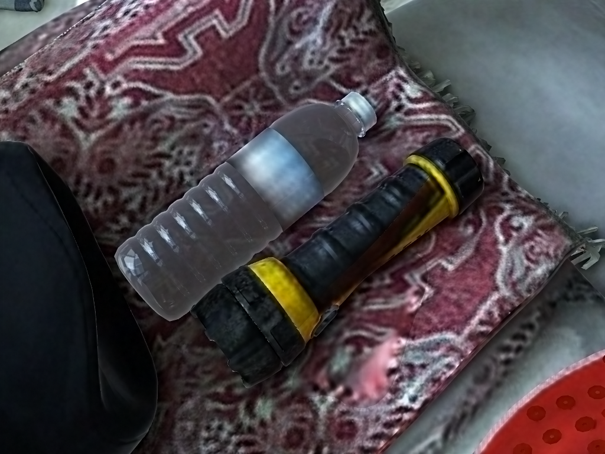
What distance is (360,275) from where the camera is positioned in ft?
1.328

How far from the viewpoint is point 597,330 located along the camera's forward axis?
16.87 inches

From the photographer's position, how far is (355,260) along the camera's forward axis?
1.305ft

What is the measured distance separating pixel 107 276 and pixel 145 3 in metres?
0.184

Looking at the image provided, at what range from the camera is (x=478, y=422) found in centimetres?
39.5

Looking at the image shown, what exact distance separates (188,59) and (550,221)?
26.5cm

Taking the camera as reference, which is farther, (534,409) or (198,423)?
(198,423)

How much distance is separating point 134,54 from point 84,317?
0.624 ft

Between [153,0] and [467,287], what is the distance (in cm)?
27.7

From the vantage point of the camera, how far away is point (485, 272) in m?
0.399

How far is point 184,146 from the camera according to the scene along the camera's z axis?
1.446 feet

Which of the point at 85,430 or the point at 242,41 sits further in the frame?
the point at 242,41

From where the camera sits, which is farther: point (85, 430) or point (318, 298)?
point (318, 298)

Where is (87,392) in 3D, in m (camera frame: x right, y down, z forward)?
(-0.107, 0.082, 0.320)

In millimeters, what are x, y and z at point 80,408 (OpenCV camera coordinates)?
(-110, 90, 319)

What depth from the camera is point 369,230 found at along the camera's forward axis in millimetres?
400

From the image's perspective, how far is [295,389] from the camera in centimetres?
39.9

